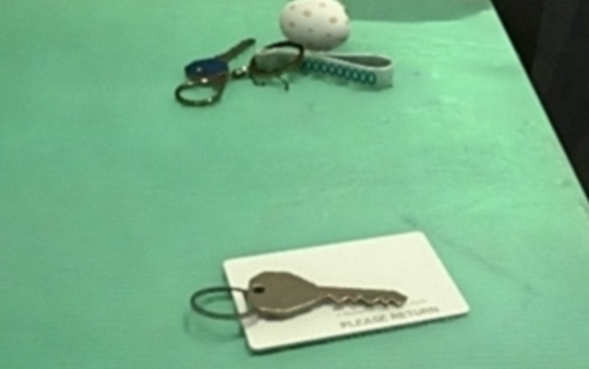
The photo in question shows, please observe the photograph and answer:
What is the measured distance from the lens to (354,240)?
43.5 centimetres

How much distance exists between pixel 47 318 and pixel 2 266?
0.040m

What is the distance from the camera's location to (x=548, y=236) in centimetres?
43.8

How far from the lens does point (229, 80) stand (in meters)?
0.549

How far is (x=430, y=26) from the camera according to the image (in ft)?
2.016

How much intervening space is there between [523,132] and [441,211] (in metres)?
0.084

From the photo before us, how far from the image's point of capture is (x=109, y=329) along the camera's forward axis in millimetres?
389

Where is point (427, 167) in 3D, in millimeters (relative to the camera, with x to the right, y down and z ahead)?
(62, -8, 483)

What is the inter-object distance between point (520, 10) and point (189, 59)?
24.5 centimetres

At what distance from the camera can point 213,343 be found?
1.255ft

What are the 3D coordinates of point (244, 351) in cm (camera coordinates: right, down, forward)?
(-1.8, 6.0, 37.9)

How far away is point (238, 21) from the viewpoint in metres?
0.619

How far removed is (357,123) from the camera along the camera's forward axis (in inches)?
20.37
